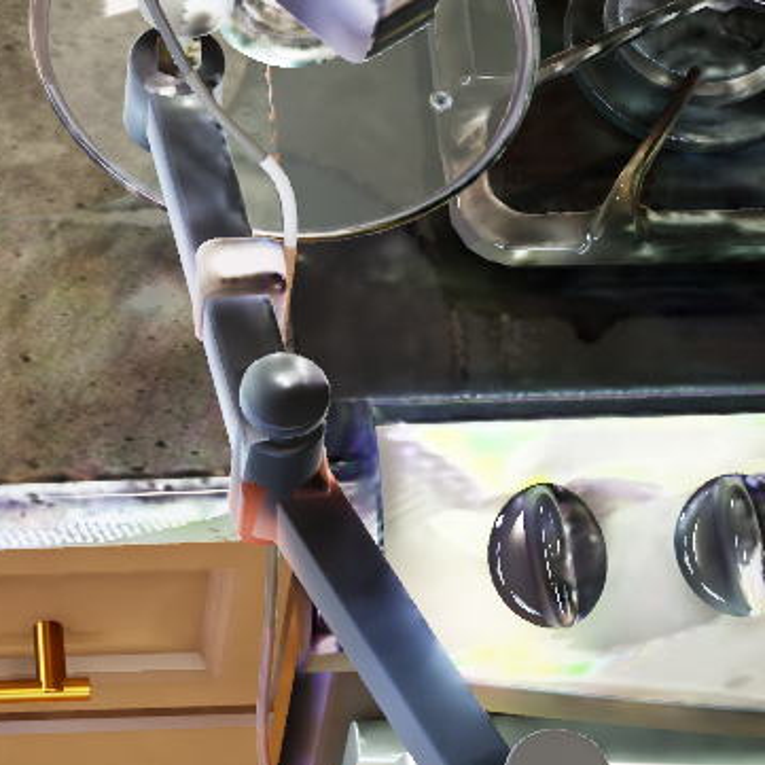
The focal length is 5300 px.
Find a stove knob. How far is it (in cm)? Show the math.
Location: (535, 543)
Endpoints: (547, 483), (547, 629)
Span in pixels = 629 - 483 = 146 px
Real span ≈ 5.7 cm
Distance from the camera = focal length * real span / span in pixels = 5300 * 5.7 / 146 = 206.9 cm
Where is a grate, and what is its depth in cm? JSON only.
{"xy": [696, 238], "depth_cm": 206.9}
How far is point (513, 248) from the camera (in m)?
2.06
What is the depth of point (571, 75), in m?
2.14
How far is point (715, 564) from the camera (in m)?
2.05
